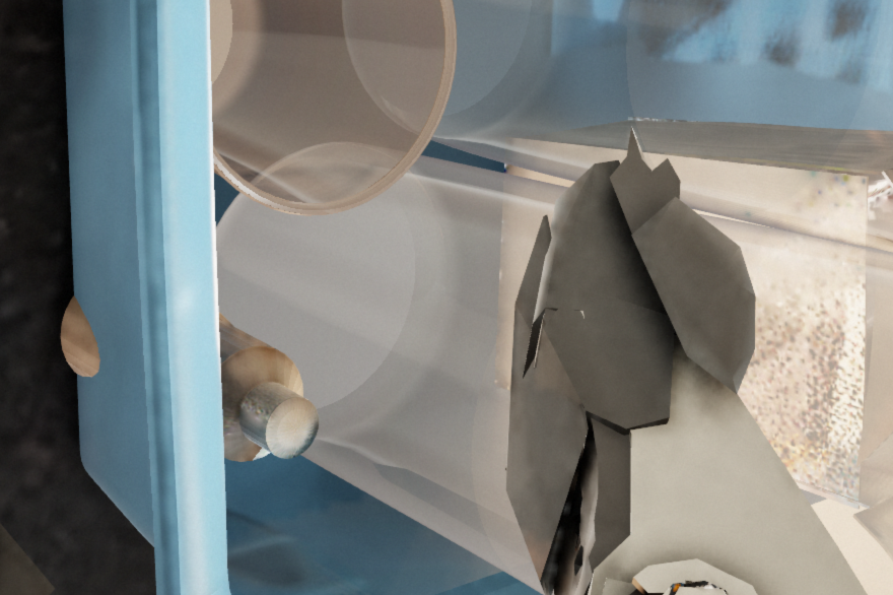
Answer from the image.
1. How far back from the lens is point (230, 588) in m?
0.216 m.
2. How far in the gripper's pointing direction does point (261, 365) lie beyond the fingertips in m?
0.044 m.
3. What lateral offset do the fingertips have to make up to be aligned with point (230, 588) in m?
0.008 m to the left.
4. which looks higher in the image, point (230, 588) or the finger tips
The finger tips.
